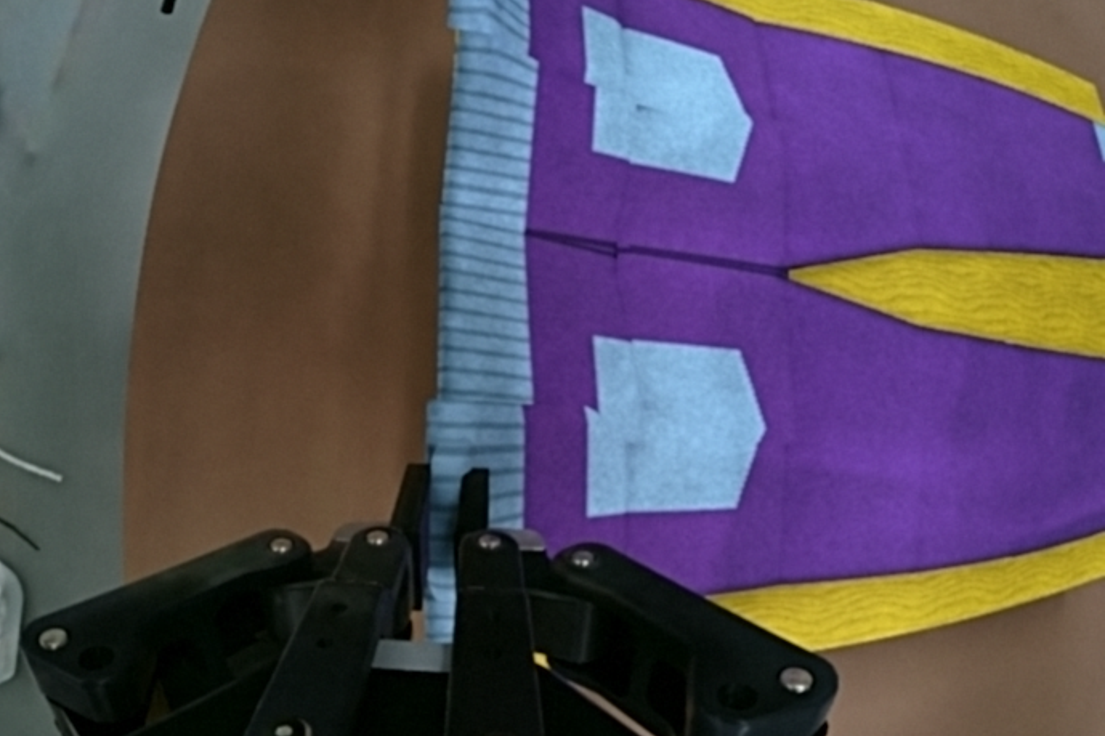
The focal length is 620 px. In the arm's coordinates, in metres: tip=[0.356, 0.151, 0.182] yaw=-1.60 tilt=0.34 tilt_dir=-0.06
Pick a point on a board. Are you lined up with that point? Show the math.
Board: pixel (1011, 292)
Where the gripper would land: (466, 475)
Error right in the picture ≈ 0.305 m
Error up in the picture ≈ 0.090 m
Picture right, in the arm's axes = (cos(yaw), sin(yaw)) = (cos(-1.60), sin(-1.60)) = (-0.029, -1.000)
Picture up, in the arm's axes = (-sin(yaw), cos(yaw)) = (1.000, -0.029)
Move = error right × picture right + error up × picture up = 0.305 × (-0.029, -1.000) + 0.090 × (1.000, -0.029) = (0.081, -0.308) m
New position = tip + move = (0.356, 0.151) + (0.081, -0.308) = (0.437, -0.157) m
Distance to move = √(0.081² + (-0.308)²) = 0.318 m
Lined up (within 0.02 m)? 0.318 ≥ 0.02, so no
